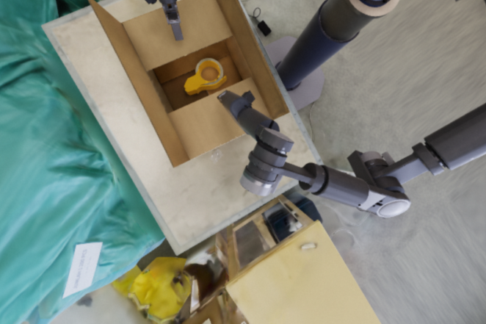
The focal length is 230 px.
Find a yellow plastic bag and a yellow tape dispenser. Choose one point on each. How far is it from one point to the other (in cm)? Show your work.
Yellow plastic bag: pixel (154, 286), depth ≈ 125.6 cm
Yellow tape dispenser: pixel (194, 80), depth ≈ 80.6 cm
Difference across the image ≈ 104.0 cm
Depth difference = 125.6 - 80.6 = 45.0 cm
Straight-line distance = √(difference across the image² + depth difference²) = √(104.0² + 45.0²) = 113.3 cm
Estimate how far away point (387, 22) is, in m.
1.782
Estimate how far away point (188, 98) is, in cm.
85.9
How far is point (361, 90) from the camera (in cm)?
175.8
